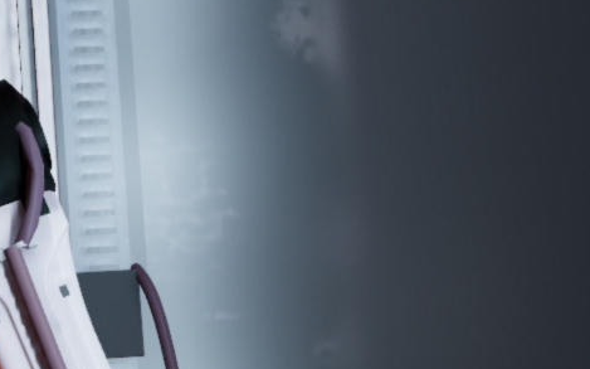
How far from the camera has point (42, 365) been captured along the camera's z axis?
1.100m

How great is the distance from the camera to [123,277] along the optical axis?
60.44 inches

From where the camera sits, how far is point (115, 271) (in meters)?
1.535

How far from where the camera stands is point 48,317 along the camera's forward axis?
3.636ft

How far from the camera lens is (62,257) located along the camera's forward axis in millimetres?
1122
